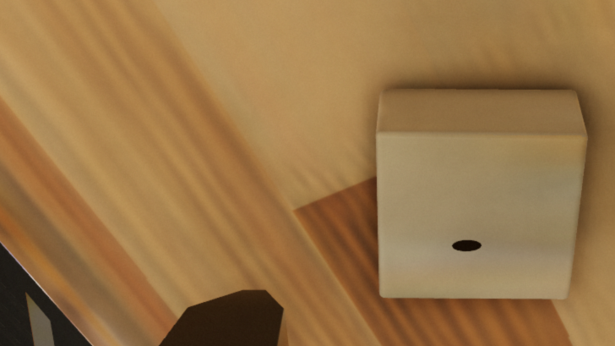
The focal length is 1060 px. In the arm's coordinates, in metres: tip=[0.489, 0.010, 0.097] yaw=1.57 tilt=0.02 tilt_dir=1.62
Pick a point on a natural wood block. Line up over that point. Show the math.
Natural wood block: at (468, 158)
Going straight down, the gripper lands at: (487, 208)
Error right in the picture ≈ -0.003 m
Error up in the picture ≈ 0.008 m
Picture right, in the arm's axes = (cos(yaw), sin(yaw)) = (cos(1.57), sin(1.57)) = (0.001, 1.000)
Picture up, in the arm's axes = (-sin(yaw), cos(yaw)) = (-1.000, 0.001)
Move = error right * picture right + error up * picture up = -0.003 * (0.001, 1.000) + 0.008 * (-1.000, 0.001) = (-0.008, -0.003) m
Goal = tip + move = (0.489, 0.010) + (-0.008, -0.003) = (0.481, 0.007) m
Distance to move = sqrt((-0.008)^2 + (-0.003)^2) = 0.009 m
Lined up before the move (within 0.02 m)? 0.009 < 0.02, so yes
